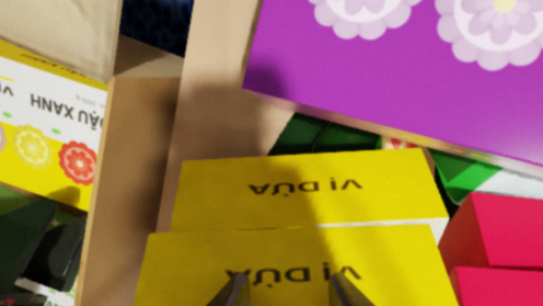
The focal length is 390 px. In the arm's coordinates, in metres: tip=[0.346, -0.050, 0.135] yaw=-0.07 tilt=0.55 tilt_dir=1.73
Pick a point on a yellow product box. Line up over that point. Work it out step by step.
Yellow product box: at (256, 193)
Where the gripper would land: (298, 229)
Error right in the image ≈ -0.023 m
Error up in the image ≈ 0.013 m
Image right, in the arm's axes = (cos(yaw), sin(yaw)) = (cos(-0.07), sin(-0.07)) = (0.998, -0.070)
Image up, in the arm's axes = (-sin(yaw), cos(yaw)) = (0.070, 0.998)
Move = error right · image right + error up · image up = -0.023 · (0.998, -0.070) + 0.013 · (0.070, 0.998) = (-0.022, 0.015) m
Target = tip + move = (0.346, -0.050) + (-0.022, 0.015) = (0.324, -0.035) m
Distance to move = √((-0.022)² + 0.015²) = 0.027 m
Already lined up (within 0.02 m)? 0.027 ≥ 0.02, so no
